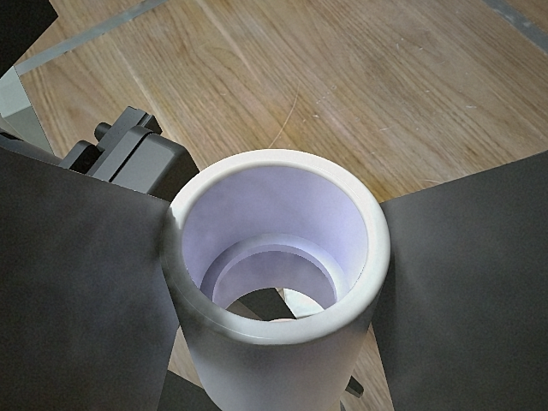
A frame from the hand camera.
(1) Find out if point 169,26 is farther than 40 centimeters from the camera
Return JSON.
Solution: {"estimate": true}
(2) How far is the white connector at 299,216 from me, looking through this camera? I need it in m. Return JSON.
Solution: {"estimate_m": 0.095}
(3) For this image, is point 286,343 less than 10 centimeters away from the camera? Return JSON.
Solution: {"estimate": true}
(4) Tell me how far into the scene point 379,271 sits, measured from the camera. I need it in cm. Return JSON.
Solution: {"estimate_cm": 7.2}
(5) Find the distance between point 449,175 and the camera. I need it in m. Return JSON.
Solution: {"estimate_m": 0.463}
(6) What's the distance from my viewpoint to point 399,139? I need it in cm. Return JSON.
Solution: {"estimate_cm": 48.7}
